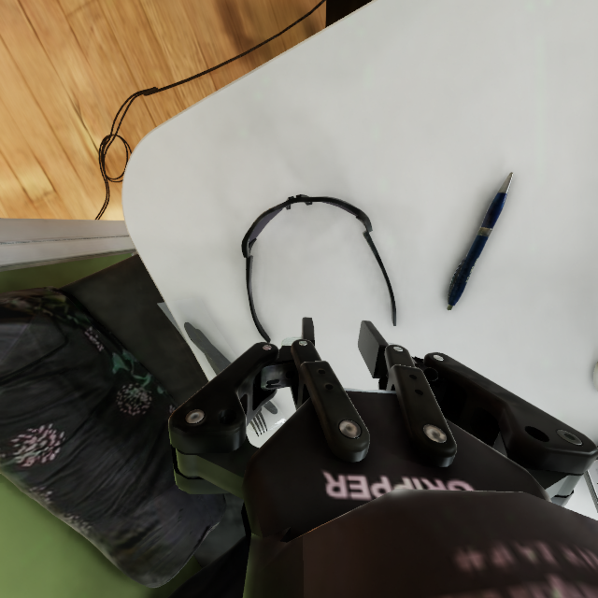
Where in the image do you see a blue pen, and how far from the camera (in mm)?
(477,248), 240 mm

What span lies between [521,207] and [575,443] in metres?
0.25

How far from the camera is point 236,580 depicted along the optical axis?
594mm

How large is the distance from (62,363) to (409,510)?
0.69 meters

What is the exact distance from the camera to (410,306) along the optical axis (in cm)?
27.7

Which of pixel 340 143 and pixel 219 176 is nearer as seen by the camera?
pixel 340 143

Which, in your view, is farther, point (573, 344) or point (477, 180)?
point (573, 344)

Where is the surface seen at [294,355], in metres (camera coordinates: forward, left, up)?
(0.114, 0.002, -0.027)

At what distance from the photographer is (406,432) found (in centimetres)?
7.5

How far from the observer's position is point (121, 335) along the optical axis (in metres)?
0.60

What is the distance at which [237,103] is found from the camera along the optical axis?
0.24 meters

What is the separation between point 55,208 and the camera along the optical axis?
102.3 centimetres

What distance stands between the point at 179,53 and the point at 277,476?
1246mm

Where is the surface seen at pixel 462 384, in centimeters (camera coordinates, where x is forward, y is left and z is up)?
(10.4, -7.2, -3.8)

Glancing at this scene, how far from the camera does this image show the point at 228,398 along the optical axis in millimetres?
82

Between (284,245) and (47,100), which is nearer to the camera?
(284,245)

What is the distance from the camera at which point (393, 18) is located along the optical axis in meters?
0.20

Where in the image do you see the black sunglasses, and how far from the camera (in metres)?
(254, 233), 0.260 metres

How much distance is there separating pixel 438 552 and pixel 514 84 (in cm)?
33.3
